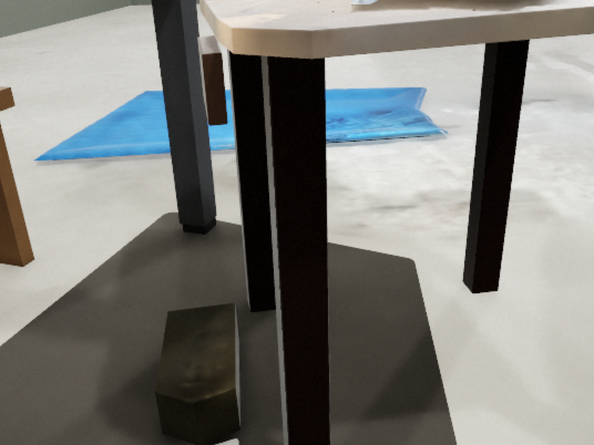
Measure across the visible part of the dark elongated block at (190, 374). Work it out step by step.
Actual size: about 9.3 cm
Opposite edges: (157, 375), (239, 374)
Apparent size = sqrt((239 - 157)^2 + (375 - 374)^2) = 82 px
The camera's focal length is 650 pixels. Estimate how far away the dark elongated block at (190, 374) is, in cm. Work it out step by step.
Depth = focal length * actual size / apparent size = 650 * 9.3 / 82 = 73.7 cm
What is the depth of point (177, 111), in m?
1.106
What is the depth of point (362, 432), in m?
0.722
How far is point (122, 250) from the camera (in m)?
1.170
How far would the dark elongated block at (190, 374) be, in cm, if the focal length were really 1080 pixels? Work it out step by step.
Depth = focal length * actual size / apparent size = 1080 * 9.3 / 82 = 122.5 cm
